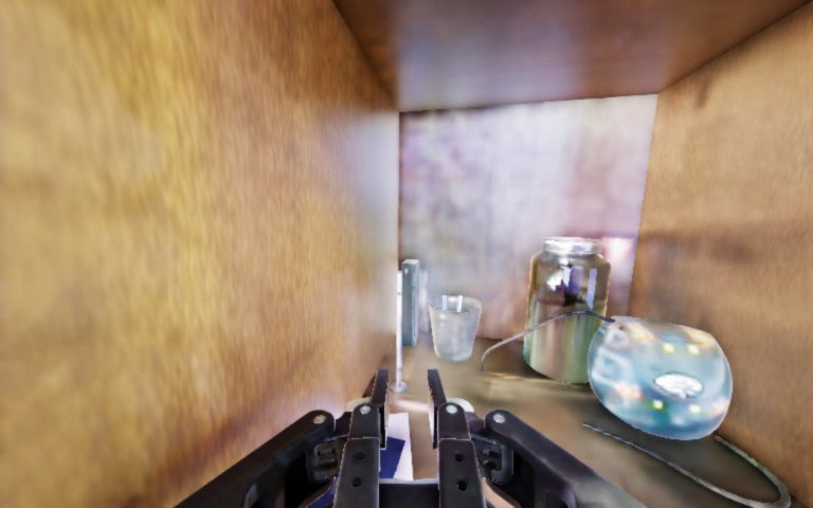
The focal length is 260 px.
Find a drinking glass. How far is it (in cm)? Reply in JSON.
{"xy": [459, 319], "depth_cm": 32.5}
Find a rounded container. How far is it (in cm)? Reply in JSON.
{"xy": [656, 392], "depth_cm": 21.6}
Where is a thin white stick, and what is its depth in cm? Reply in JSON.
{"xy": [398, 387], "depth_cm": 29.3}
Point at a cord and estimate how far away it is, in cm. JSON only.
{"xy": [784, 499], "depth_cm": 17.9}
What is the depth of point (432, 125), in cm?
38.7
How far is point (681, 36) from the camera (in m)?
0.223
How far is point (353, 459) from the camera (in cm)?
8.0
